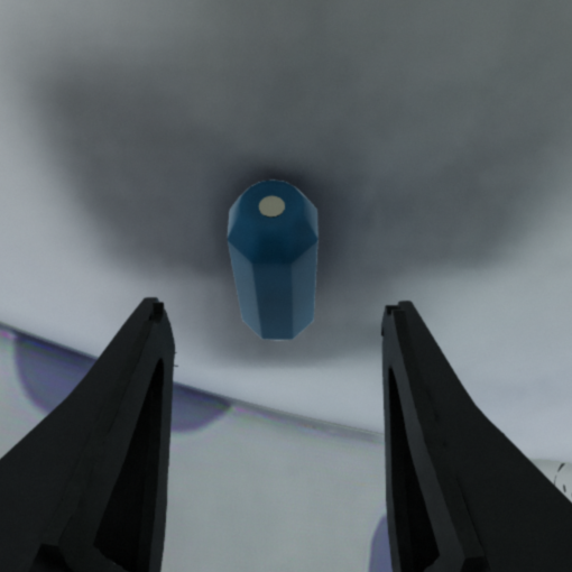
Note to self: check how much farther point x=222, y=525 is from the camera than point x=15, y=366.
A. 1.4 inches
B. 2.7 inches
A

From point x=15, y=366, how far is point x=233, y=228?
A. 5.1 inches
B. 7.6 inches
A

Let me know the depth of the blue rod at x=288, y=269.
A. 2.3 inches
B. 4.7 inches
B

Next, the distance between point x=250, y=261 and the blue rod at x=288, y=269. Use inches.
0.3 inches.

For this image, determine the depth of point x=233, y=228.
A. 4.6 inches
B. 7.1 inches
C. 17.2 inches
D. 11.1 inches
A

